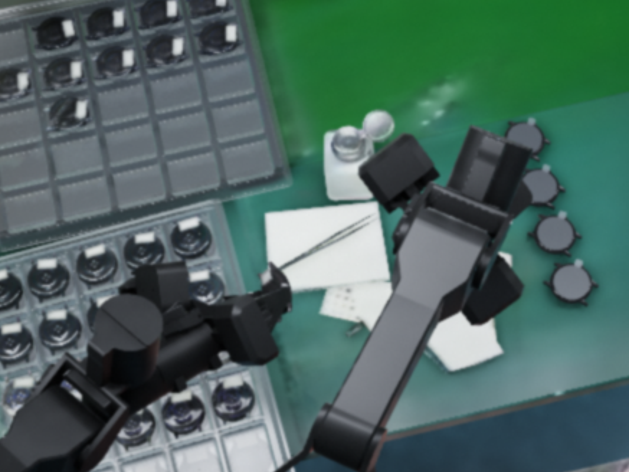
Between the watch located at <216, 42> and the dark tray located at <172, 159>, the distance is 0.15 metres.
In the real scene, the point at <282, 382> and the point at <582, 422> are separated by 0.87 metres, point to point.
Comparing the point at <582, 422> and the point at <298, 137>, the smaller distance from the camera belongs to the point at <298, 137>.
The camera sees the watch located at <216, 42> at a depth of 1.56 metres.
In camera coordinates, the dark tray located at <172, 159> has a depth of 1.52 metres.
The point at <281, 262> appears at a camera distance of 1.47 metres.
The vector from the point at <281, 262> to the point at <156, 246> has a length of 0.14 metres.
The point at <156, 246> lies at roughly 1.46 metres from the camera.
